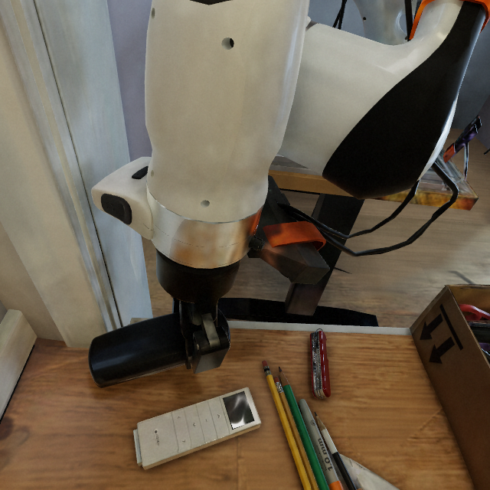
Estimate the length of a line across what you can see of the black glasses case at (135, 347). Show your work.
Actual span ~ 6.1 cm
Opposite edges: (129, 324), (144, 376)
Span in the image = sqrt((144 - 129)**2 + (376 - 324)**2) = 54 px
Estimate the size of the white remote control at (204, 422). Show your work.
Actual span ~ 13.3 cm
Opposite edges: (135, 448), (254, 404)
Span in the image = sqrt((254 - 135)**2 + (448 - 404)**2) = 127 px
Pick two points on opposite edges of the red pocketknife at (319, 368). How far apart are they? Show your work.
Actual span ~ 8.9 cm
Opposite edges: (316, 330), (322, 398)
Span in the image = sqrt((322 - 316)**2 + (398 - 330)**2) = 68 px
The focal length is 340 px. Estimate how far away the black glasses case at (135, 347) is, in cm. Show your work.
Depth = focal length * actual span / span in the image = 340 * 6.1 / 54 = 38.4 cm
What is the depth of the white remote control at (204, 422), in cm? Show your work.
Depth = focal length * actual span / span in the image = 340 * 13.3 / 127 = 35.6 cm
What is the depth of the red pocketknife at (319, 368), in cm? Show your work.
Depth = focal length * actual span / span in the image = 340 * 8.9 / 68 = 44.5 cm
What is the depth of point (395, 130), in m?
0.199
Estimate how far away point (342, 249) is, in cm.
35.2
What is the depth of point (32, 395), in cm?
38.4
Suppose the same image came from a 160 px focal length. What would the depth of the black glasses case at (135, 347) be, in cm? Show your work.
Depth = focal length * actual span / span in the image = 160 * 6.1 / 54 = 18.1 cm
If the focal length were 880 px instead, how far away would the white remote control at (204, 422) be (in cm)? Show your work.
Depth = focal length * actual span / span in the image = 880 * 13.3 / 127 = 92.2 cm
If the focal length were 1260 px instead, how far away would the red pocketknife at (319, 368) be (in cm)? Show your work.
Depth = focal length * actual span / span in the image = 1260 * 8.9 / 68 = 164.9 cm
